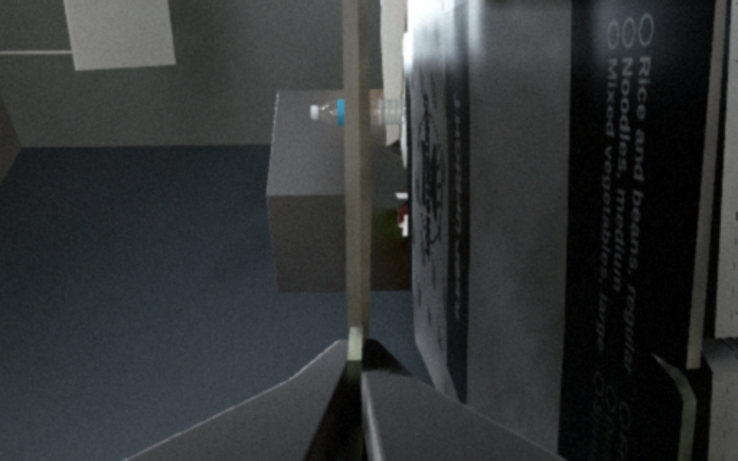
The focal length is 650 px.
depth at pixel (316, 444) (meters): 0.064
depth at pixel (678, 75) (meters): 0.090
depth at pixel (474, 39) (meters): 0.219
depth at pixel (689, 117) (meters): 0.088
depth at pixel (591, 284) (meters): 0.127
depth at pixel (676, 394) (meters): 0.095
